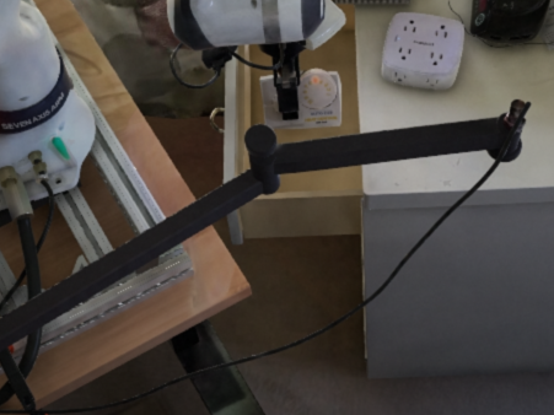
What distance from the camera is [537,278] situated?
7.211 ft

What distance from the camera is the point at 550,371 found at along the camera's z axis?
252.6cm

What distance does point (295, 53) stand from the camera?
184.9cm

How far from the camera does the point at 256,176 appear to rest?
126.7cm

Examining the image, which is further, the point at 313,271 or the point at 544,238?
the point at 313,271

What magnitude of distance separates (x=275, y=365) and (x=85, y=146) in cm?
87.1

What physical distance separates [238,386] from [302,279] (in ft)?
1.013

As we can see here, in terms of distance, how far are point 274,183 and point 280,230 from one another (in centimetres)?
84.3

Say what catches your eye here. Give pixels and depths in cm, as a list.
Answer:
- white power strip (424,59): 200.5 cm

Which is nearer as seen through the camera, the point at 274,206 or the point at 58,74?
the point at 58,74

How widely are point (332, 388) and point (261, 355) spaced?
3.460 ft

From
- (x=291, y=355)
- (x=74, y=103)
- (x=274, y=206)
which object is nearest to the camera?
(x=74, y=103)

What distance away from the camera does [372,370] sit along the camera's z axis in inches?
98.92

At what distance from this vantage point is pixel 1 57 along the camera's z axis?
1558 millimetres

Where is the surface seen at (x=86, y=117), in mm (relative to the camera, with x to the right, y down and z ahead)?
(-241, -114, 1824)

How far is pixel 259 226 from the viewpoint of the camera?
6.919ft

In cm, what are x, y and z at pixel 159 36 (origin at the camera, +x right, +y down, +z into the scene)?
(-20.7, -30.1, 252.4)

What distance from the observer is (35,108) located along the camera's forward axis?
5.580 ft
